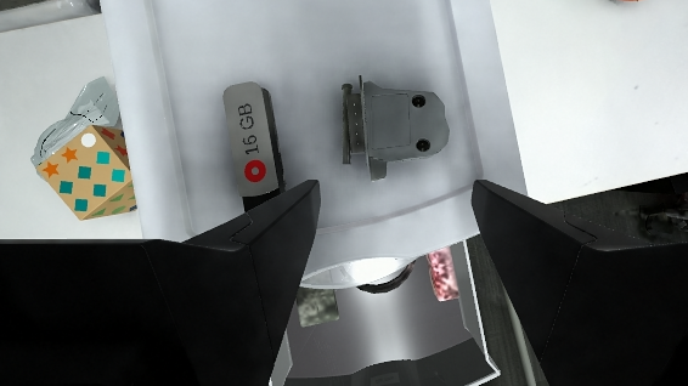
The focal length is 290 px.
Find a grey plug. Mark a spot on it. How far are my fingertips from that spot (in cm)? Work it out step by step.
Where the fingertips would meet: at (396, 193), depth ≈ 11.2 cm
Grey plug: at (400, 129), depth ≈ 12.2 cm
Ahead = object depth - fingertip depth = 12.2 - 11.2 = 1.0 cm
Right of the fingertips ≈ 0.3 cm
Down from the fingertips ≈ -2.6 cm
Straight-line distance = √(ahead² + right² + down²) = √(1.0² + 0.3² + (-2.6)²) = 2.8 cm
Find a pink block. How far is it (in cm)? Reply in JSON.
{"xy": [446, 278], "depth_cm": 22.5}
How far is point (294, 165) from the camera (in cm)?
13.7
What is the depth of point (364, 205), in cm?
13.8
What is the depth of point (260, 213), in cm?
7.5
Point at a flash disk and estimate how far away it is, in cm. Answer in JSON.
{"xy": [260, 140], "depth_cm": 12.4}
